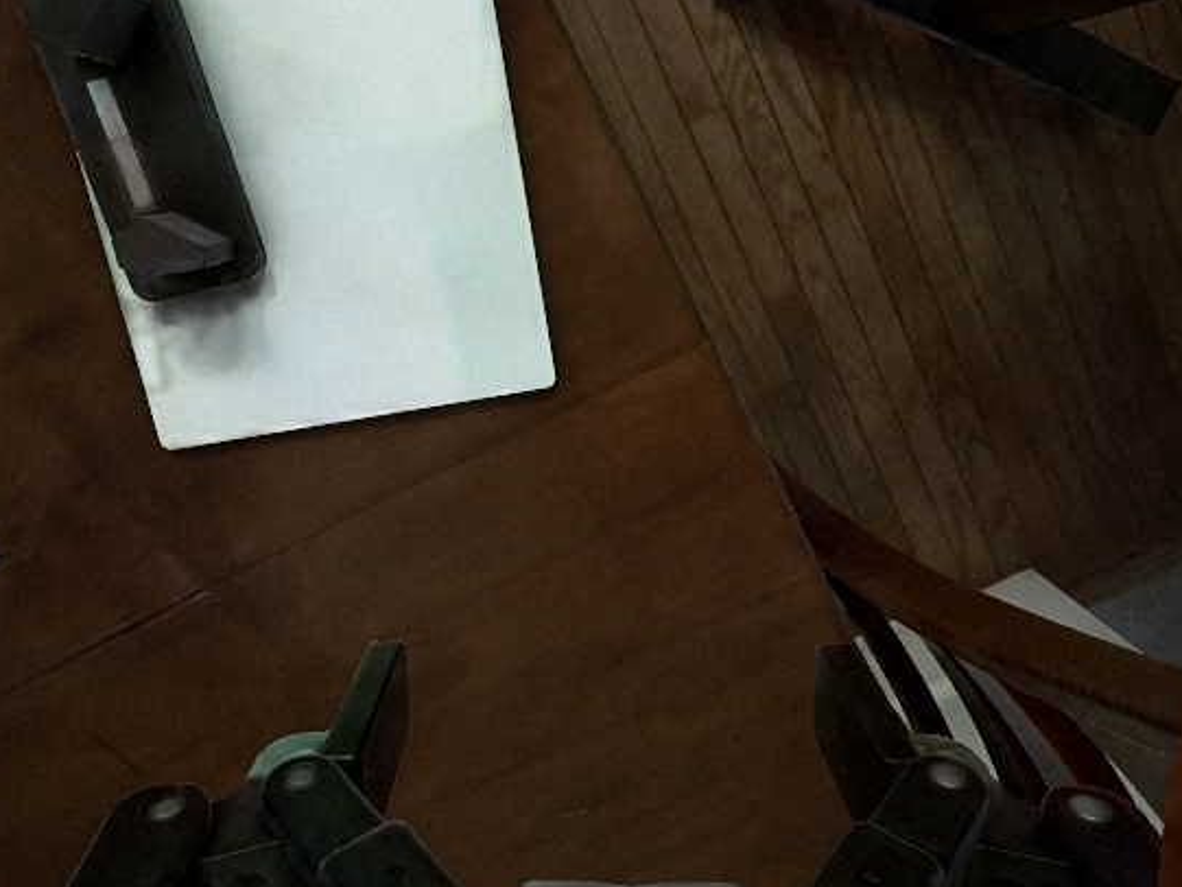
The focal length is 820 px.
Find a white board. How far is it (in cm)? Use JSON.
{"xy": [254, 252], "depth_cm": 37.8}
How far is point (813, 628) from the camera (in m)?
0.459
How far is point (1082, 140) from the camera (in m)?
1.154
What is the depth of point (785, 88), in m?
1.121
